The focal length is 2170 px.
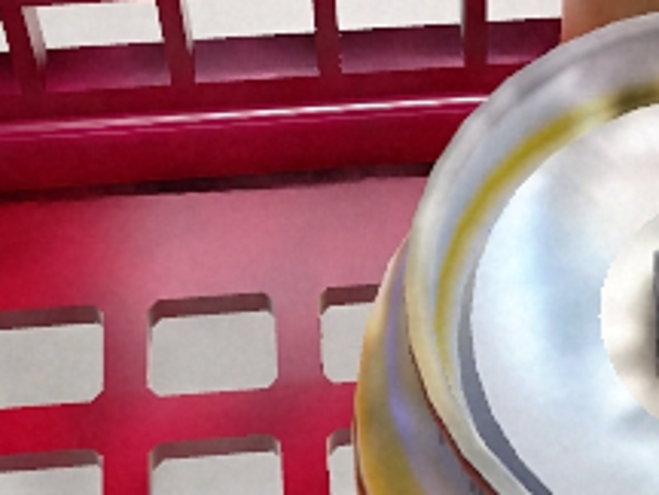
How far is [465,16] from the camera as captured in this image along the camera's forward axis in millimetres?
336

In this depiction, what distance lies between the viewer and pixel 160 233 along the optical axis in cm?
36.0

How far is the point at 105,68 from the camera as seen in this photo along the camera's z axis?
34.9 centimetres

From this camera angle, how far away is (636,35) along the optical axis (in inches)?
7.08

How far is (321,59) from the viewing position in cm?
34.3

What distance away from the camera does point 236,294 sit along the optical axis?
1.157 feet

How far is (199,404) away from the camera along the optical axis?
341 mm

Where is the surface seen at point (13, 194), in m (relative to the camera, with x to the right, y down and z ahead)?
(-0.052, -0.009, 0.366)

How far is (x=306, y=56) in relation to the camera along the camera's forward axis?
34.8 centimetres

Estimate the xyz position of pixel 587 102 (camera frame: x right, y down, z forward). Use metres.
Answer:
(0.022, -0.012, 0.184)

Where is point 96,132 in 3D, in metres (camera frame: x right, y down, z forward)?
(-0.037, -0.018, 0.351)

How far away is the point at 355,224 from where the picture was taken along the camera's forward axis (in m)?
0.359
